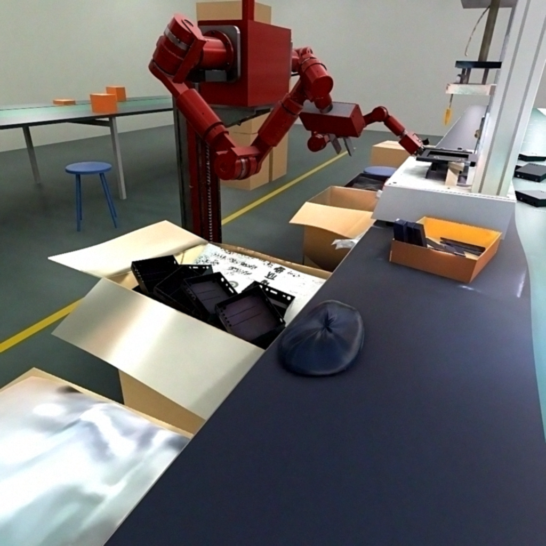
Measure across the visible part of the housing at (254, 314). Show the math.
Actual span ~ 11.1 cm
Opposite edges: (225, 328), (273, 305)
Apparent span = sqrt((273 - 225)**2 + (328 - 305)**2) = 53 px
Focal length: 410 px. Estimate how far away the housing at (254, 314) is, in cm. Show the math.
Distance from the camera = focal length * actual span / apparent span = 410 * 11.1 / 53 = 85.9 cm
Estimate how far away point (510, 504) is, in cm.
41.6
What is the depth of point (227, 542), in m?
0.376
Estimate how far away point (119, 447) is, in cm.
62.5
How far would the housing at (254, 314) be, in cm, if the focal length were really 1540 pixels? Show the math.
Distance from the camera = focal length * actual span / apparent span = 1540 * 11.1 / 53 = 322.5 cm
